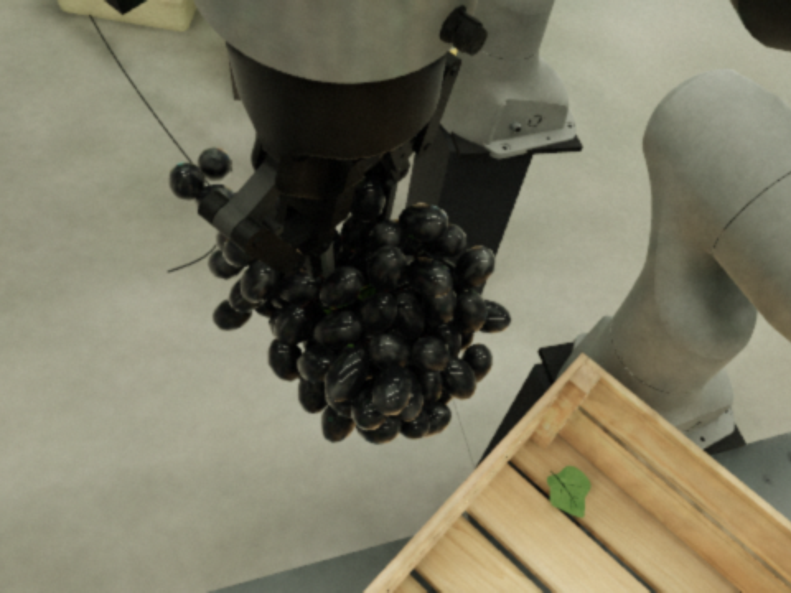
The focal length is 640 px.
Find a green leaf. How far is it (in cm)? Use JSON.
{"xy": [575, 483], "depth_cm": 66.2}
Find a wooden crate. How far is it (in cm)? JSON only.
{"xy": [650, 486], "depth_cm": 63.8}
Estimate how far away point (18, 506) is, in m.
0.96
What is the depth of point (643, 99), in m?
1.96
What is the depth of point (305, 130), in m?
0.21
